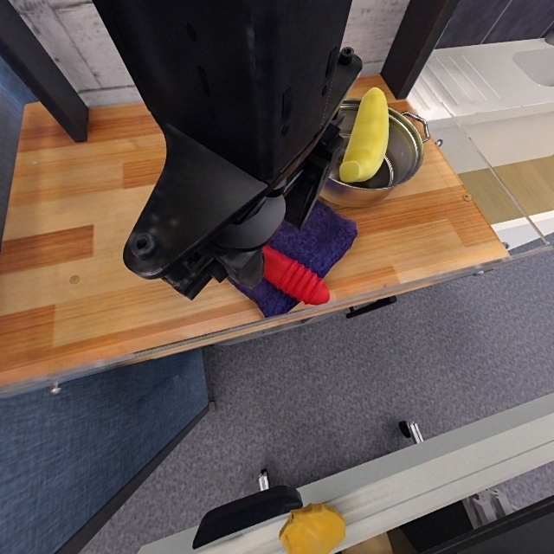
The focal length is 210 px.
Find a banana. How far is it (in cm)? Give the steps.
Pixel: (364, 133)
Opposite edges: (352, 132), (387, 143)
Size in pixels = √((387 - 352)² + (143 - 132)²) = 37 px
Physical size ≈ 3.1 cm
Depth = focal length × physical size / size in pixels = 210 × 3.1 / 37 = 17.6 cm
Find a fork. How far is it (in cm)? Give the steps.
Pixel: (296, 274)
Opposite edges: (284, 293), (302, 264)
Size in pixels = √((302 - 284)² + (293 - 264)²) = 34 px
Physical size ≈ 2.3 cm
Depth = focal length × physical size / size in pixels = 210 × 2.3 / 34 = 14.2 cm
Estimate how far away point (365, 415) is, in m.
0.66
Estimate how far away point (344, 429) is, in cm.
64.3
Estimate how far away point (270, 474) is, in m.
0.60
